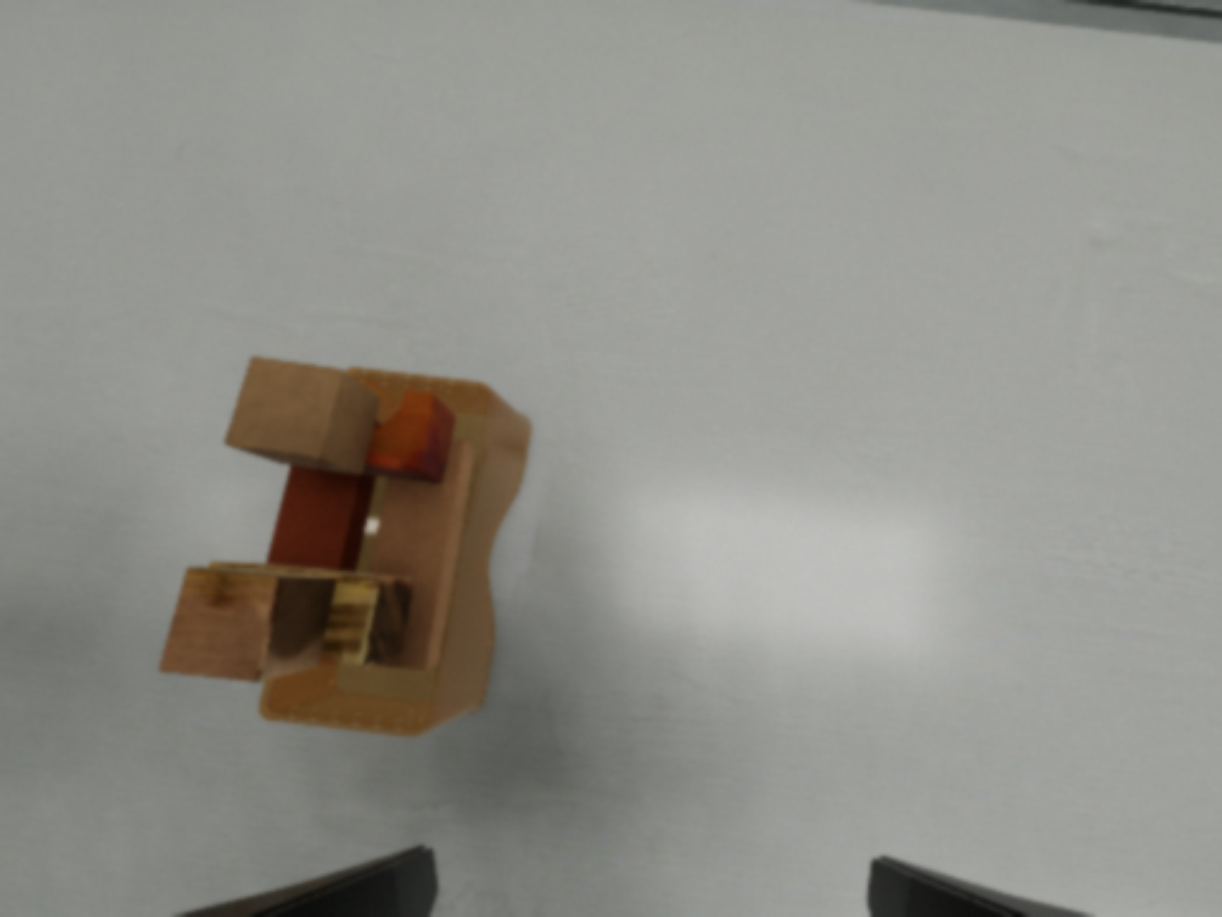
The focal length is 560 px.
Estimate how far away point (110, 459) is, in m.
0.309
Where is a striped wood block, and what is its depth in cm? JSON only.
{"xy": [370, 610], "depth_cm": 18.7}
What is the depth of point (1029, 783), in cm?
28.5
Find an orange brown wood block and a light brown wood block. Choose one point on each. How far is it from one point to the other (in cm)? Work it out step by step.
Orange brown wood block: at (398, 457), depth ≈ 19.9 cm
Light brown wood block: at (406, 520), depth ≈ 22.3 cm
Difference in the image plane ≈ 2.7 cm
Depth difference = 22.3 − 19.9 = 2.4 cm
Straight-line distance = √(difference in the image plane² + depth difference²) = √(2.7² + 2.4²) = 3.6 cm
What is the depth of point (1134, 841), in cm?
28.1
